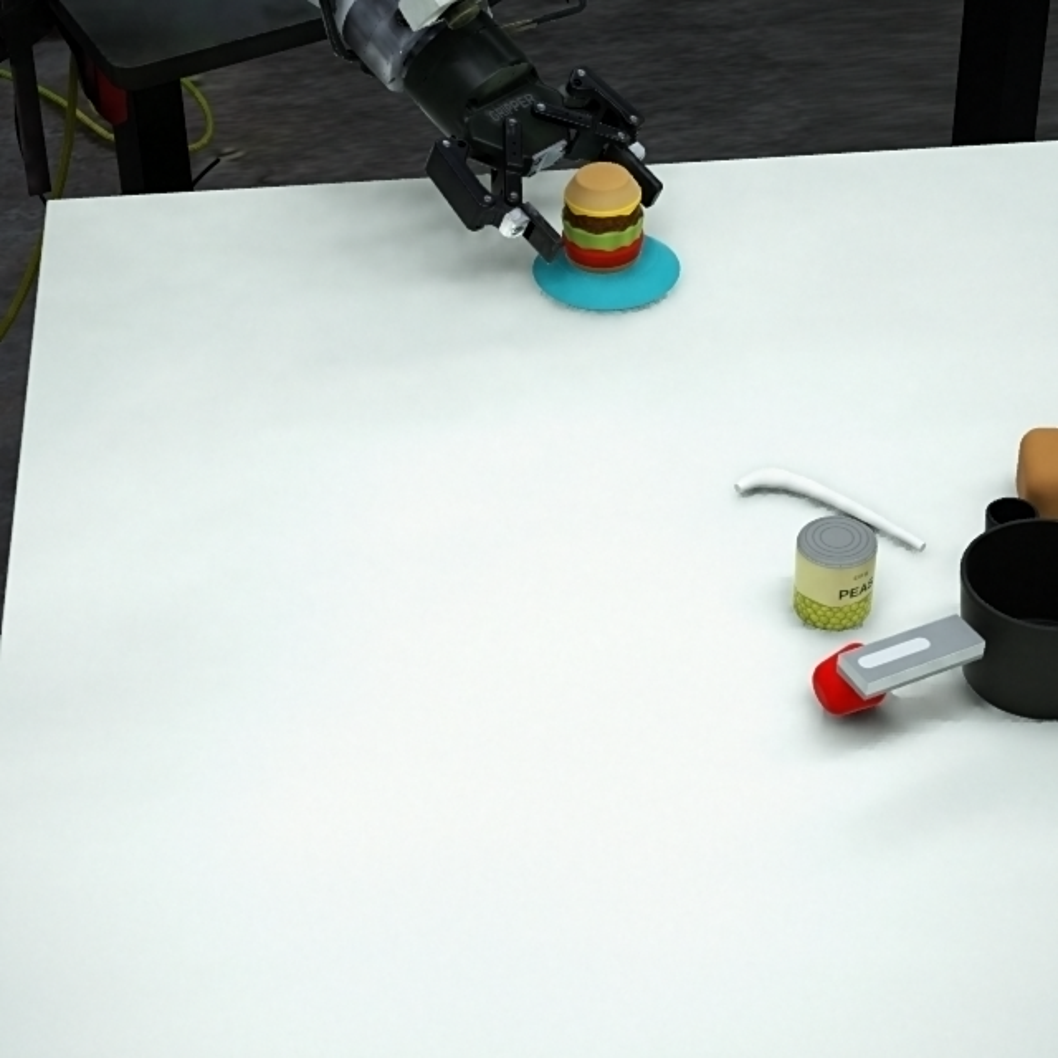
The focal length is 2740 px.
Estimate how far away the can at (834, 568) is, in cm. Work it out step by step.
Physical span ≈ 6.4 cm
Edge pixels: (831, 631), (838, 516)
Span in the image = sqrt((838 - 831)^2 + (631 - 516)^2) = 115 px
Distance = focal length * physical span / span in the image = 2740 * 6.4 / 115 = 152.5 cm
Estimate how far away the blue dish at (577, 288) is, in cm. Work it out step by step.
Physical span ≈ 9.3 cm
Edge pixels: (541, 289), (679, 264)
Span in the image = sqrt((679 - 541)^2 + (289 - 264)^2) = 140 px
Distance = focal length * physical span / span in the image = 2740 * 9.3 / 140 = 182.0 cm
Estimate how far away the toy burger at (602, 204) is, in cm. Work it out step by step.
Physical span ≈ 7.2 cm
Edge pixels: (602, 162), (602, 274)
Span in the image = 274 - 162 = 112 px
Distance = focal length * physical span / span in the image = 2740 * 7.2 / 112 = 176.1 cm
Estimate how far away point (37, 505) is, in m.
1.615
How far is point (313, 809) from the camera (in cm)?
141.3
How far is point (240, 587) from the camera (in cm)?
155.2
